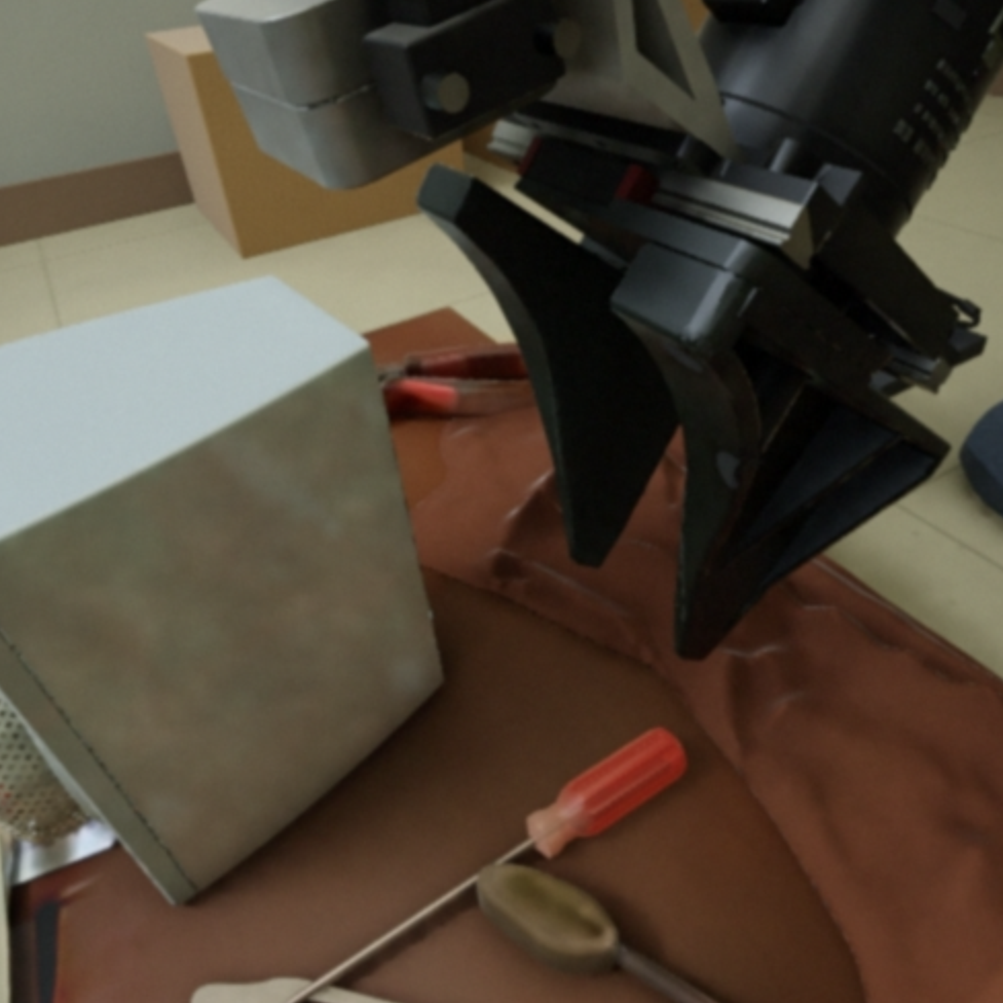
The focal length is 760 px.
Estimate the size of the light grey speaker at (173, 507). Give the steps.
Real size ≈ 17.6 cm
Opposite edges: (121, 312), (263, 844)
Size in pixels = √((263 − 121)² + (844 − 312)²) = 551 px
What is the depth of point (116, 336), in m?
0.226
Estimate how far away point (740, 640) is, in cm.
30.6
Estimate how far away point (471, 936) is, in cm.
23.0
